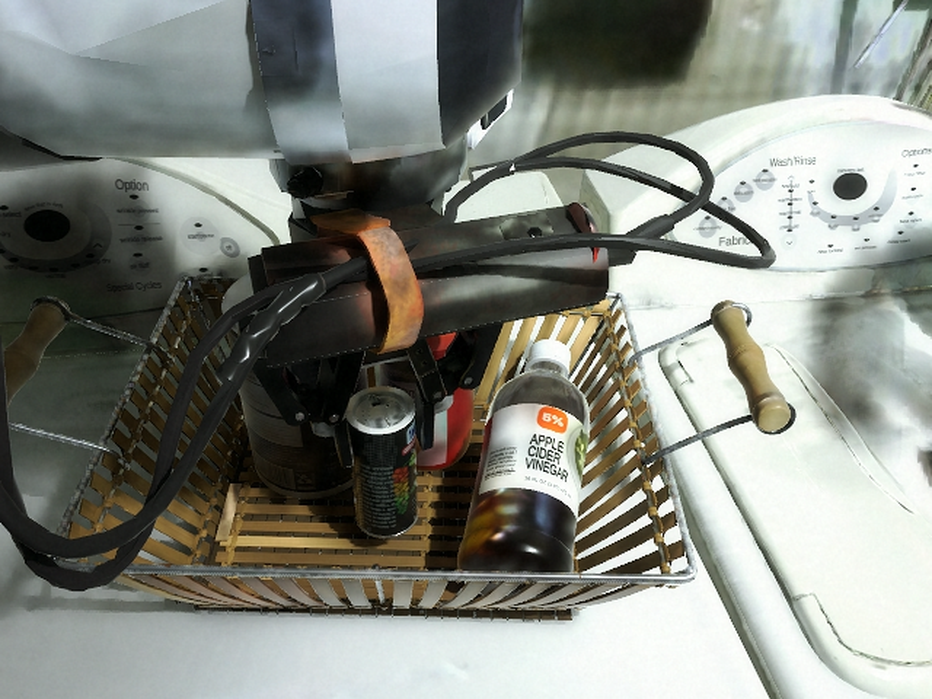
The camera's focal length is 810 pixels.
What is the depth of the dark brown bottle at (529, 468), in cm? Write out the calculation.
Actual size: about 6.5 cm
Endpoints: (479, 462), (582, 475)
Apparent size = sqrt((582 - 479)^2 + (475 - 462)^2) = 104 px
Depth = focal length * actual size / apparent size = 810 * 6.5 / 104 = 50.6 cm
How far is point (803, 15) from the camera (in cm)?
102.2
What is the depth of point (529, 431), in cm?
50.6
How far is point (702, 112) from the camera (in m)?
1.07
